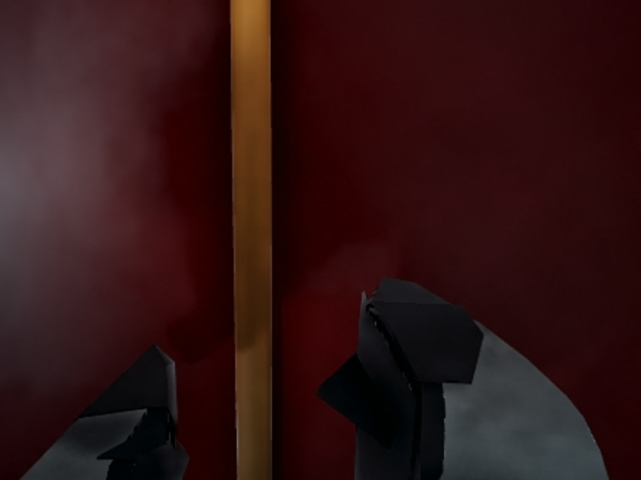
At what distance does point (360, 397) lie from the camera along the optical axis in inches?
4.05

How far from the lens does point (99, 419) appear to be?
112mm

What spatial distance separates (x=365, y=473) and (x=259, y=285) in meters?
0.039

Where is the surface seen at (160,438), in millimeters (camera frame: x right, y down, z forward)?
(-21, 26, 112)

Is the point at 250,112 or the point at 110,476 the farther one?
the point at 250,112

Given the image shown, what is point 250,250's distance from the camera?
0.136 meters

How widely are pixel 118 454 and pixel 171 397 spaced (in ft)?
0.047

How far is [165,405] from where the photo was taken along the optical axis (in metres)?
0.114

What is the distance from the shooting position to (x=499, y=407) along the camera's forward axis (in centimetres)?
9.1

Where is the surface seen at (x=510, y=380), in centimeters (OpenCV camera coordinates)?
(2.1, 1.6, 9.3)

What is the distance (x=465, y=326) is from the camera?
0.331 ft

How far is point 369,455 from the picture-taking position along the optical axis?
0.361 ft

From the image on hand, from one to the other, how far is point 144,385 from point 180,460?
0.038 feet

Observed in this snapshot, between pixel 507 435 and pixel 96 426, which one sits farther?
pixel 96 426

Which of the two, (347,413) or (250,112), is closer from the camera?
(347,413)

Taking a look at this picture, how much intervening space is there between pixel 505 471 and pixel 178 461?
0.048 m

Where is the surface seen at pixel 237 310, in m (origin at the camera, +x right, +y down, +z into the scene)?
(-0.014, 0.012, 0.142)

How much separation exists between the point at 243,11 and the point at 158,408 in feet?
0.190

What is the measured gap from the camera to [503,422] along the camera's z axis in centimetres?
9.0

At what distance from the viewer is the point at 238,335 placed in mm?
144

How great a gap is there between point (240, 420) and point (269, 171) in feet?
0.158
